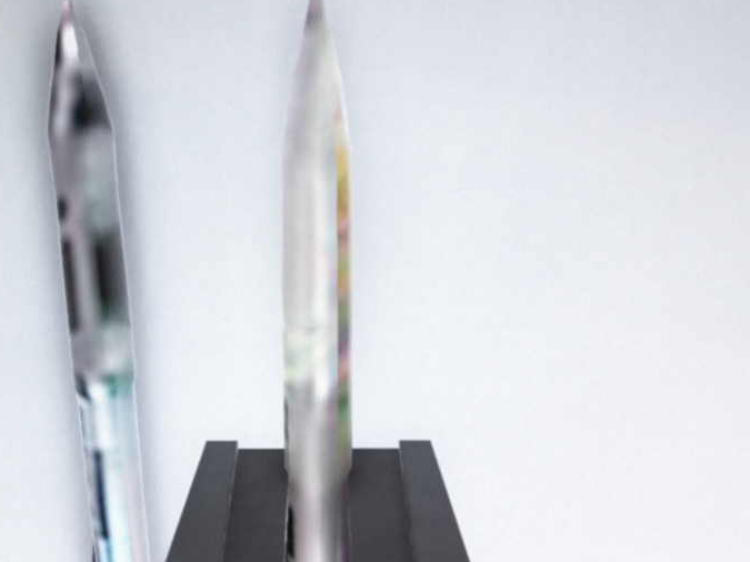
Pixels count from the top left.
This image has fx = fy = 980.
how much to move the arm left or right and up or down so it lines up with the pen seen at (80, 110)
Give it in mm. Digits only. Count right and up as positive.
[-35, 55]
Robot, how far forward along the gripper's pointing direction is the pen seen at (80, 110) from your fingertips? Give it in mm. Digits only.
23
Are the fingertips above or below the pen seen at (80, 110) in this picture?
below
